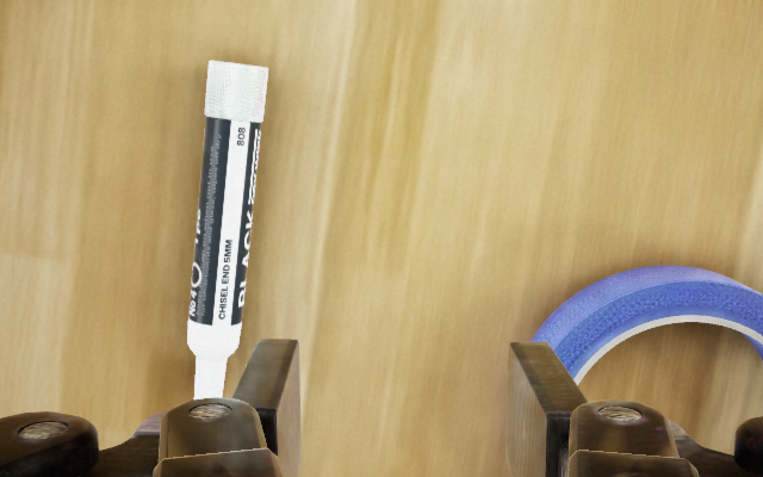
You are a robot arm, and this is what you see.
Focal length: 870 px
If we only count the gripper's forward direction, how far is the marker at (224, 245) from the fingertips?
11.7 centimetres
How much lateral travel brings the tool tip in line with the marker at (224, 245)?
5.2 centimetres left
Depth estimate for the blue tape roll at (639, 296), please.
26.4 centimetres
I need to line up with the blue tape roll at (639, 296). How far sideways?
7.4 centimetres right
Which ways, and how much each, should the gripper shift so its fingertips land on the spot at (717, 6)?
10.1 centimetres right, 8.2 centimetres up, 13.4 centimetres forward
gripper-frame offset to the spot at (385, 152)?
0.3 centimetres left, 3.6 centimetres up, 13.4 centimetres forward
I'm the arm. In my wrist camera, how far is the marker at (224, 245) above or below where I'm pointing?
0.9 centimetres up
